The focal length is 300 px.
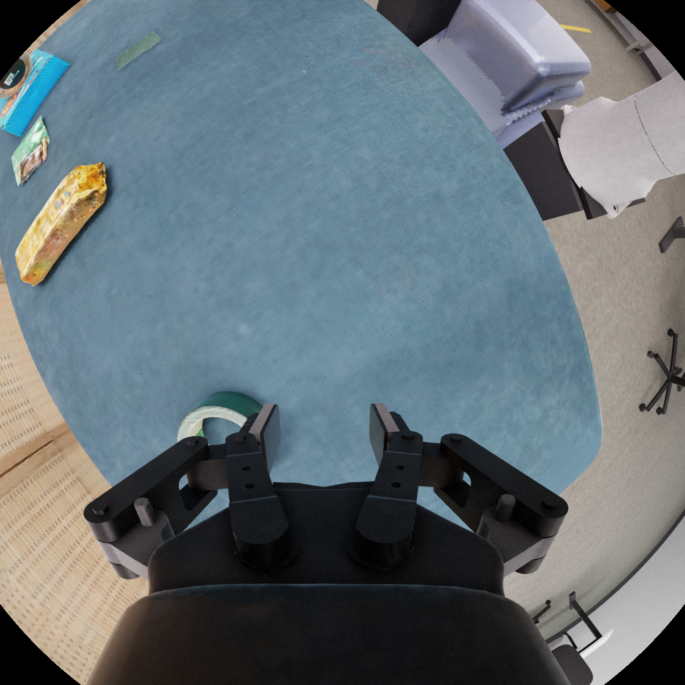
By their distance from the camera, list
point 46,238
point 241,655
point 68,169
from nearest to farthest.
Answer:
point 241,655
point 46,238
point 68,169

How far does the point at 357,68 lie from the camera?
0.816 ft

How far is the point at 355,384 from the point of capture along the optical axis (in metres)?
0.31

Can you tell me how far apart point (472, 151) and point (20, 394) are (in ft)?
3.24

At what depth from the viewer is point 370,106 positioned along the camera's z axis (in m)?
0.26

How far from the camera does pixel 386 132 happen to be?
267 millimetres

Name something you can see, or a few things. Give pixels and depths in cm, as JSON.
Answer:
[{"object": "golden snack package", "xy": [84, 188], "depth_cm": 21.8}]

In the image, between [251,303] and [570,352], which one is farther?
[570,352]

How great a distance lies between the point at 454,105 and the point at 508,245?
189mm

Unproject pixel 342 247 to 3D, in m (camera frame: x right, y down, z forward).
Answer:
(0.000, -0.095, 0.286)

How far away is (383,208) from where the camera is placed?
0.28 metres

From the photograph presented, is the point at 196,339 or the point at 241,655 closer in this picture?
the point at 241,655

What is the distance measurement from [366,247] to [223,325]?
0.549 ft

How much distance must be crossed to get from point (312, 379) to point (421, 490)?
0.20 meters

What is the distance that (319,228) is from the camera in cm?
28.2

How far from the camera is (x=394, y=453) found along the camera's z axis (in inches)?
3.48

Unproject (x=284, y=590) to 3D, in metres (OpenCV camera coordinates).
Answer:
(-0.006, 0.026, 0.023)

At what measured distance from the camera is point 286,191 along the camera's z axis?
0.27 m
